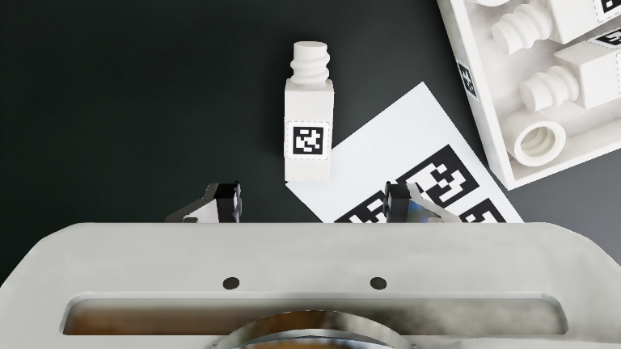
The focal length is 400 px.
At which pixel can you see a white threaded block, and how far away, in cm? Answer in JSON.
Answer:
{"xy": [302, 89], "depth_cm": 24.6}

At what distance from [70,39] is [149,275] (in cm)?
20.3

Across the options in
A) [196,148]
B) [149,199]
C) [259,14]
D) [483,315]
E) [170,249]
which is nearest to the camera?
[483,315]

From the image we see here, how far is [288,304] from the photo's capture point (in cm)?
12.1

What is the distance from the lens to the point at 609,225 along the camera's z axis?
0.329 meters

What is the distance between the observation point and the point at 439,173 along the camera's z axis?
11.97 inches

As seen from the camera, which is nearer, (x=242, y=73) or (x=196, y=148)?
(x=242, y=73)

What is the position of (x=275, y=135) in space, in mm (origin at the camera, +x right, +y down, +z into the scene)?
(-25, -28, 289)

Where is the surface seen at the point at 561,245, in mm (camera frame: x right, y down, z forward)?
(87, 25, 140)

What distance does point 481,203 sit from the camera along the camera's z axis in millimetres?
318

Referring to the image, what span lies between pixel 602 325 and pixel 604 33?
0.704 ft

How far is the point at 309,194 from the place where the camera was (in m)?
0.313

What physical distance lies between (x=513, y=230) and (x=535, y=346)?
63mm

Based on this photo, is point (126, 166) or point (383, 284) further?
point (126, 166)

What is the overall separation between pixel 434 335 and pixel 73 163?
0.289 m

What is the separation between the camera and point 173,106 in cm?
27.9

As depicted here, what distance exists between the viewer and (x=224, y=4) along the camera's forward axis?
0.247 meters

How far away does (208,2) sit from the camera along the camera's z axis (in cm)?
24.7
